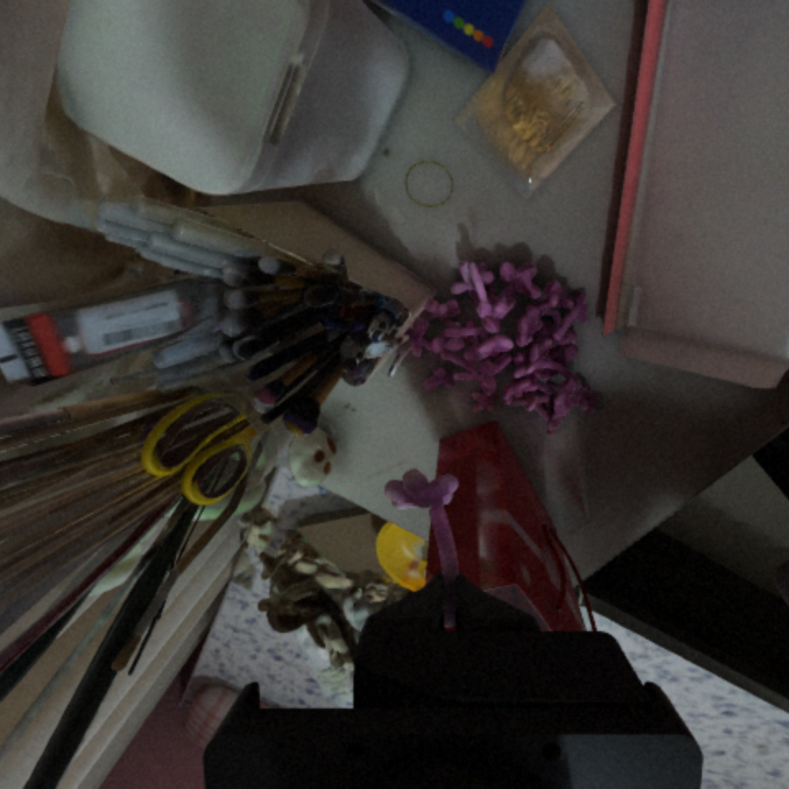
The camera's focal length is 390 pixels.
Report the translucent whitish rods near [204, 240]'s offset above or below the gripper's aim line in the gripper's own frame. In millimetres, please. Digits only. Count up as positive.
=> 173
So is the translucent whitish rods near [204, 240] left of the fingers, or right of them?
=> left
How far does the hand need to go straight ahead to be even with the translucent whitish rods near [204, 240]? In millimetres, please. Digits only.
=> 61
